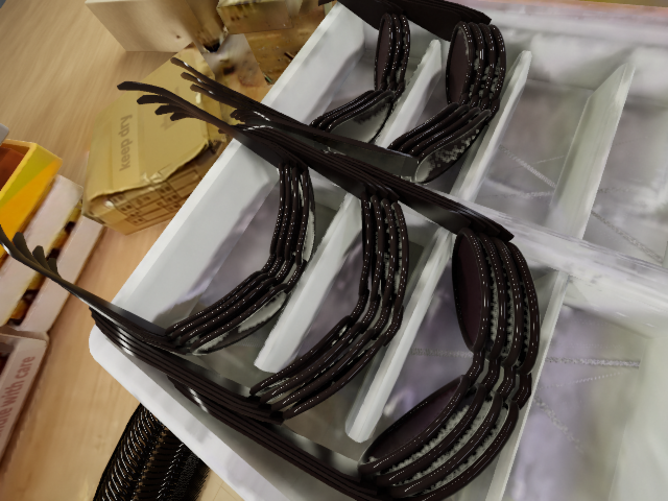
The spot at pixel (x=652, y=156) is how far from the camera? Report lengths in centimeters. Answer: 19.7 cm
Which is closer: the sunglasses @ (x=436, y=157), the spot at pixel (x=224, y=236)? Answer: the sunglasses @ (x=436, y=157)
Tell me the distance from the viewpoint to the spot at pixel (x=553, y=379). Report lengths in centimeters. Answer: 16.0 cm
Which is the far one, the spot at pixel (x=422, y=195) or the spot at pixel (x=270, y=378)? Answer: the spot at pixel (x=422, y=195)
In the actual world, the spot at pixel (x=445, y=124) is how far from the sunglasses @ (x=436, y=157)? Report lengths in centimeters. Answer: 2.0 cm
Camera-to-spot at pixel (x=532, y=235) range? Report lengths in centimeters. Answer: 15.9 cm
